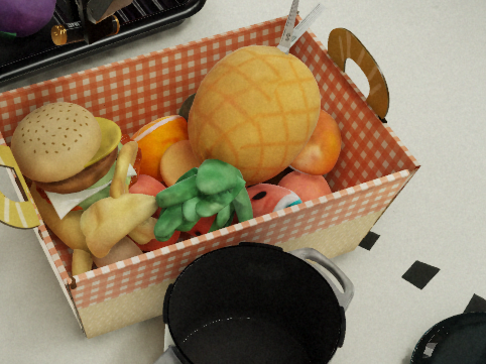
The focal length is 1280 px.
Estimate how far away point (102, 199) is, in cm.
89.9
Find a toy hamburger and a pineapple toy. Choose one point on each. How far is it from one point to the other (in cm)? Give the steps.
Toy hamburger: at (51, 155), depth ≈ 89.3 cm
Pineapple toy: at (236, 97), depth ≈ 88.3 cm
Gap in the image plane ≈ 13.4 cm
Depth gap = 89.3 − 88.3 = 1.0 cm
Straight-line distance = √(gap in the image plane² + depth gap²) = √(13.4² + 1.0²) = 13.4 cm
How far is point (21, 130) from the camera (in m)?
0.91
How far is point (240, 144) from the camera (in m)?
0.88
